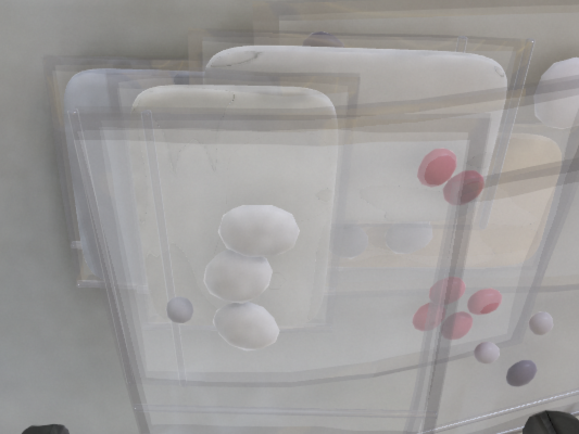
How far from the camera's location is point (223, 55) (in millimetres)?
91

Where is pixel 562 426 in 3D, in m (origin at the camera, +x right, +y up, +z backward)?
(0.032, -0.025, -0.094)

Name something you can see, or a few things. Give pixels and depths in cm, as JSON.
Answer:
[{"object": "clear packet", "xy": [216, 310], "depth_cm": 9.5}]

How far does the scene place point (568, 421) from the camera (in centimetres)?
9.5

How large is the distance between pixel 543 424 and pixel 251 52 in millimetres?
56

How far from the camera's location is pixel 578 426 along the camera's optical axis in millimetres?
94

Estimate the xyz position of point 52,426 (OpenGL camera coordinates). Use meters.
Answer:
(-0.029, -0.026, -0.096)

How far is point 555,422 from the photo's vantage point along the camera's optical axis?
95 mm

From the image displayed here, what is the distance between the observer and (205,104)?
8.7 centimetres

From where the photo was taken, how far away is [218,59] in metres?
0.09

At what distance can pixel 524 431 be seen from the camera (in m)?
0.10

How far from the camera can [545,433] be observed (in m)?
0.09

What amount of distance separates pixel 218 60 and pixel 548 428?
58mm
